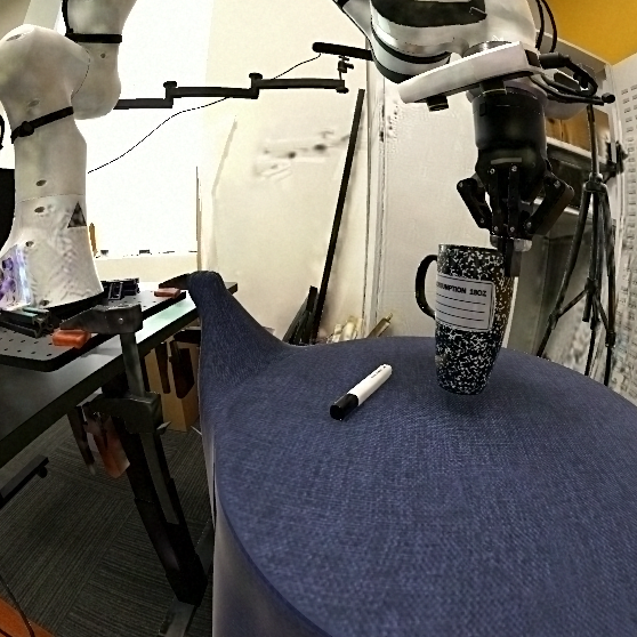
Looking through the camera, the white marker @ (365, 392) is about 37.7 centimeters away.
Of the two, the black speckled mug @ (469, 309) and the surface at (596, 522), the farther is the black speckled mug @ (469, 309).
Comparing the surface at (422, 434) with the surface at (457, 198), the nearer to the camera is the surface at (422, 434).
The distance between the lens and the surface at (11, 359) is 21.5 centimeters.
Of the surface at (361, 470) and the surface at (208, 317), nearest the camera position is the surface at (361, 470).
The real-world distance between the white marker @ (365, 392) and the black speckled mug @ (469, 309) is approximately 15.2 centimeters.
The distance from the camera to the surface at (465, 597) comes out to 13.6 centimeters.
